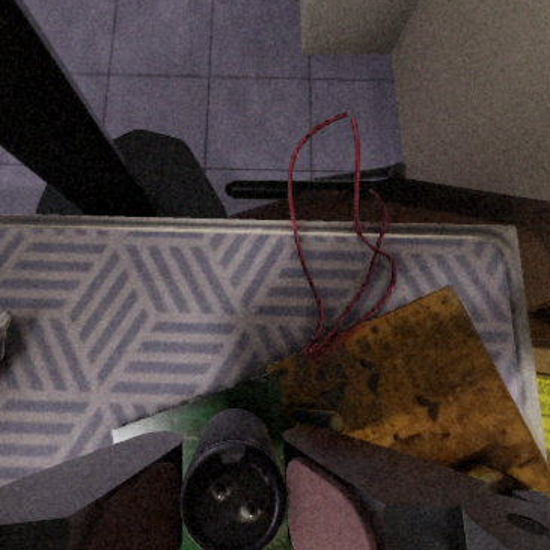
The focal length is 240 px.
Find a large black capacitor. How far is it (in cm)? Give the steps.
Position in the image: (222, 490)
Edge pixels: (182, 484), (284, 484)
Size in the image = 284 - 182 = 102 px
Actual size ≈ 3.2 cm
Depth = focal length * actual size / size in the image = 240 * 3.2 / 102 = 7.5 cm
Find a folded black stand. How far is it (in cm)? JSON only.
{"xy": [255, 189], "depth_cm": 41.4}
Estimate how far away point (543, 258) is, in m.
0.302
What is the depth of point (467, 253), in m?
0.149
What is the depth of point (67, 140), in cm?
39.5
